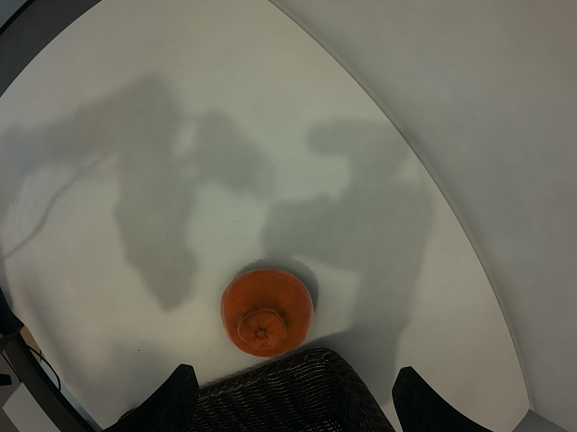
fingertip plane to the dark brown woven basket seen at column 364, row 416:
34 millimeters
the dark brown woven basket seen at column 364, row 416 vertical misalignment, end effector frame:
Down 99 millimeters
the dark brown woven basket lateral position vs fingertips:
Right 62 millimeters
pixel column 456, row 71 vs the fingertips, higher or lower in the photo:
Higher
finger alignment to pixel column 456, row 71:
Right 145 millimeters / up 184 millimeters
